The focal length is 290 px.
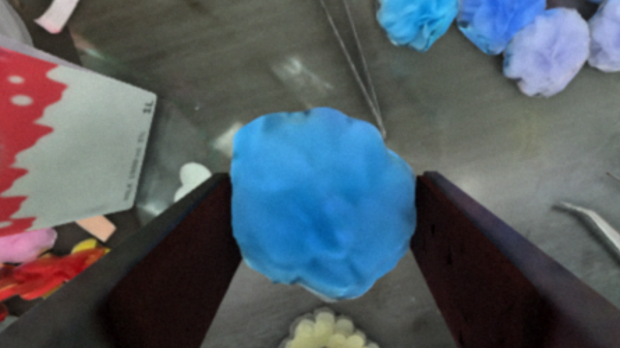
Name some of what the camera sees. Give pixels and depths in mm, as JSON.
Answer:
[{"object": "blue fabric flower", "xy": [343, 205], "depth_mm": 65}, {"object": "pale yellow petal", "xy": [351, 344], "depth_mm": 191}]

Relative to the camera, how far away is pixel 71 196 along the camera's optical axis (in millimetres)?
150

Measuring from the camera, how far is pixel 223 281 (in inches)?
2.48

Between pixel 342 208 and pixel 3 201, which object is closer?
pixel 342 208

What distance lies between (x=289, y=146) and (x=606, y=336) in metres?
0.053

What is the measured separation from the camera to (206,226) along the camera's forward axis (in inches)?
2.16

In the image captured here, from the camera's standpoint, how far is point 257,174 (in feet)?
0.213

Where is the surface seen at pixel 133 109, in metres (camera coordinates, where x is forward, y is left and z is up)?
(0.173, 0.100, 0.037)

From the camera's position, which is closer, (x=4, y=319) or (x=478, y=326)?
(x=478, y=326)

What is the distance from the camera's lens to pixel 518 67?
0.172m

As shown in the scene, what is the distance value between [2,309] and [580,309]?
0.305 meters

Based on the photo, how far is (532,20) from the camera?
6.47 inches

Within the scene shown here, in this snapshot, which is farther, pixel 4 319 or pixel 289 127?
pixel 4 319

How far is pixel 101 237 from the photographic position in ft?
0.670

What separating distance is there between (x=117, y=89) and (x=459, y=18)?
0.203 metres

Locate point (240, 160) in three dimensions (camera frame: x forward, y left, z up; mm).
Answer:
(66, 15, 3)

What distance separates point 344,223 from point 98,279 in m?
0.046

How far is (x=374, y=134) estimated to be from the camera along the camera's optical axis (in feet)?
0.218
